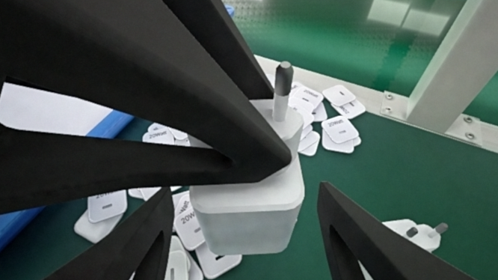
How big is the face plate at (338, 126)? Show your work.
Actual size ≈ 3.1 cm
Edges: (331, 118), (347, 140)
Apparent size = √((347 − 331)² + (140 − 118)²) = 27 px
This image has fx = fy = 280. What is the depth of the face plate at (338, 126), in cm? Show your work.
Distance = focal length × actual size / apparent size = 280 × 3.1 / 27 = 32.1 cm
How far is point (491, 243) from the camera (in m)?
0.224
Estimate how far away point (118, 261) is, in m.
0.061
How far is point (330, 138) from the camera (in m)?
0.288
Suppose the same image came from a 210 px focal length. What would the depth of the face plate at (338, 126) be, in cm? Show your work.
Distance = focal length × actual size / apparent size = 210 × 3.1 / 27 = 24.1 cm
